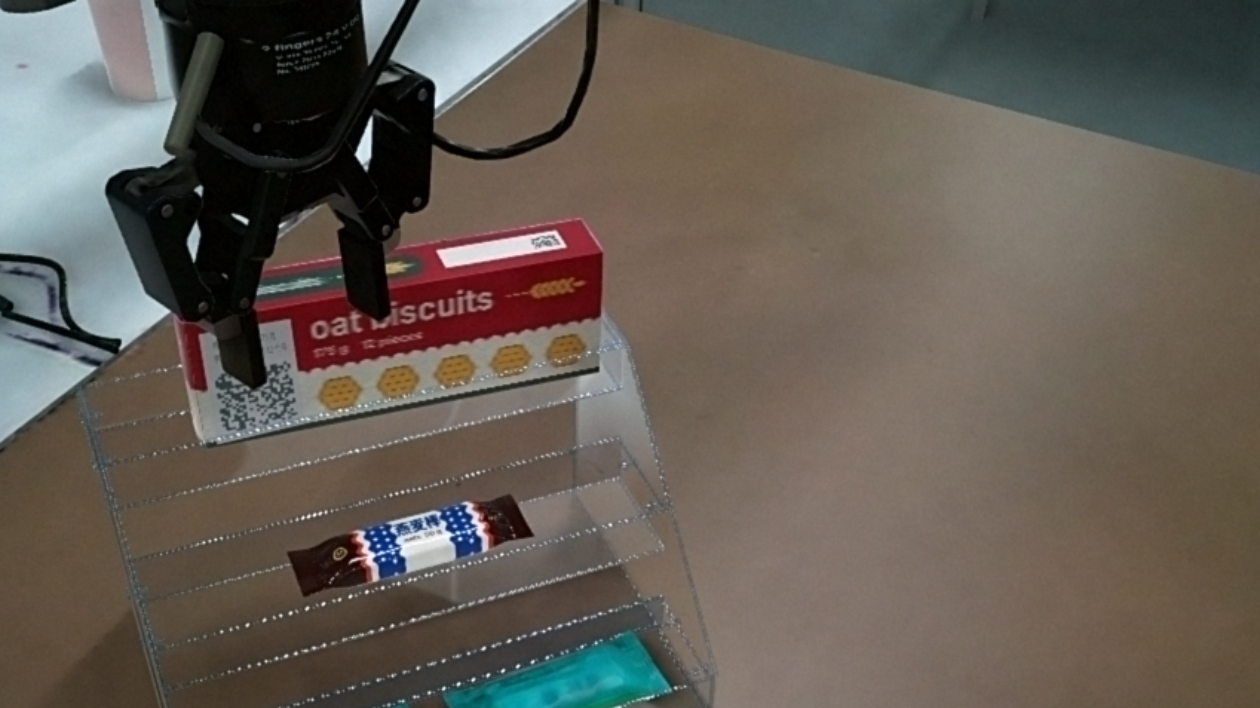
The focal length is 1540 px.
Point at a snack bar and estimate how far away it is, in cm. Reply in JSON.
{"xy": [313, 563], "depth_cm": 89.3}
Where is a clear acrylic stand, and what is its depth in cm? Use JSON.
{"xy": [582, 499], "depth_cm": 96.1}
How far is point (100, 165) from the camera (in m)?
1.381
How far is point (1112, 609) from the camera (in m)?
1.015
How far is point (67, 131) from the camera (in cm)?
142.3
